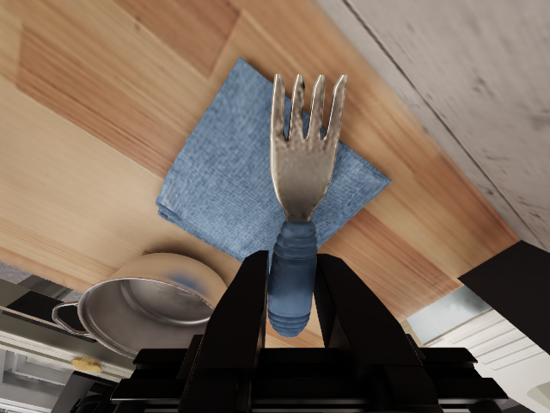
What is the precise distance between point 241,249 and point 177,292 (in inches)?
3.01

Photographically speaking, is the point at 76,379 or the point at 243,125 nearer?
the point at 243,125

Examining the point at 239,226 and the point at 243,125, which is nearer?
the point at 243,125

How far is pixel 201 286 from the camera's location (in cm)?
11.2

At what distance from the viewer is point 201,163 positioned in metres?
0.094

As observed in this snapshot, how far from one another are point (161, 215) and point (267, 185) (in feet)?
0.242

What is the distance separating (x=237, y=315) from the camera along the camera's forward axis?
50 mm

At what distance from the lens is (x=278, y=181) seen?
69 millimetres

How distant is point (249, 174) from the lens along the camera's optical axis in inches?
3.78

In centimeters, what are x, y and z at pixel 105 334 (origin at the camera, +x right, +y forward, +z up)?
(-12.6, 12.6, -9.5)

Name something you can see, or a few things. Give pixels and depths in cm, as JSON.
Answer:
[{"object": "fork", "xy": [308, 170], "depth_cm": 6.7}]

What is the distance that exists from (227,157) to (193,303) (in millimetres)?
134

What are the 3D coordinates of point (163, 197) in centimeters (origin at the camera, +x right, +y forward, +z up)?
(-6.7, 10.2, 0.5)

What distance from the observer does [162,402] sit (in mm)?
42

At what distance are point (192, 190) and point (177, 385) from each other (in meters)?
0.083

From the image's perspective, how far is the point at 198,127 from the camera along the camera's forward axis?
3.39 inches

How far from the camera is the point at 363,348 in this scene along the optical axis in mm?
43

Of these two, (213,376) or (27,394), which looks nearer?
(213,376)
